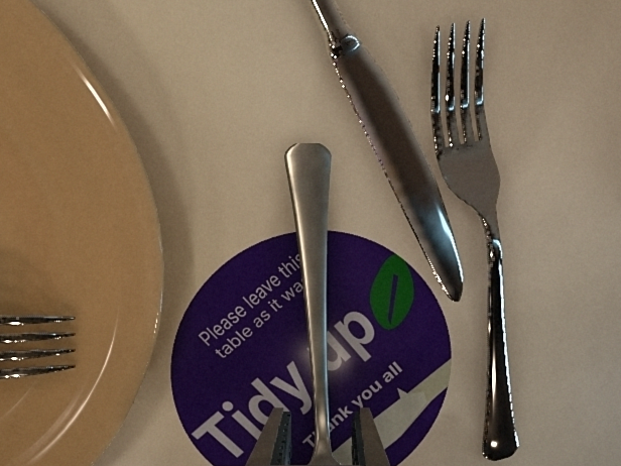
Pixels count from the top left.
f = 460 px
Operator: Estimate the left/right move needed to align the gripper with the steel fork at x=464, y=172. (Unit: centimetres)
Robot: Right by 6.0 centimetres.
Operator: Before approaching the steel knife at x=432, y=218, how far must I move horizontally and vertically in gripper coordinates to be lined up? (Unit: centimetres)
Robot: Right by 4.7 centimetres / up by 8.5 centimetres.
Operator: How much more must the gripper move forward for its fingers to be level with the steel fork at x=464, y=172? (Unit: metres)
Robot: 0.028 metres.
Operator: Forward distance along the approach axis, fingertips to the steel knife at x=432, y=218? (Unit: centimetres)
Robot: 2.9 centimetres.
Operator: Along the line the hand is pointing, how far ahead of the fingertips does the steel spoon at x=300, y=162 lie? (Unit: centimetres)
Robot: 2.1 centimetres.
